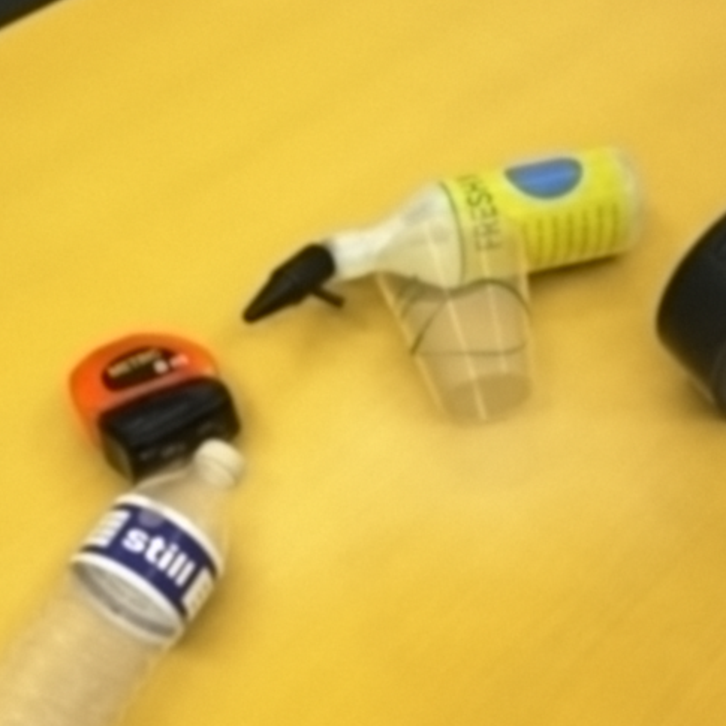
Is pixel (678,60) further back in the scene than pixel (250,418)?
Yes

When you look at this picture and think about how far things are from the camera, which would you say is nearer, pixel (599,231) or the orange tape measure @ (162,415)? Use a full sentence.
Of pixel (599,231) and the orange tape measure @ (162,415), the camera is closer to the orange tape measure @ (162,415).

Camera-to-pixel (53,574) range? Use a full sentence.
From where the picture was taken, pixel (53,574) is about 20.7 in away.

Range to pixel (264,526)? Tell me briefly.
The distance between the lens and pixel (264,526) is 21.4 in.

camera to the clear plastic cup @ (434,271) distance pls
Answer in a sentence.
The distance between the camera and the clear plastic cup @ (434,271) comes out to 22.3 in.

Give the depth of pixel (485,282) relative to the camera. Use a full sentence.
From where the picture was taken, pixel (485,282) is about 22.1 in away.

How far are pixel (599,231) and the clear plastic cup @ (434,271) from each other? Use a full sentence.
From pixel (599,231) to the clear plastic cup @ (434,271) it is 4.9 in.

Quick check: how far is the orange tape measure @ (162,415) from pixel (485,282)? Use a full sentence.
The distance from the orange tape measure @ (162,415) to pixel (485,282) is 7.3 in.

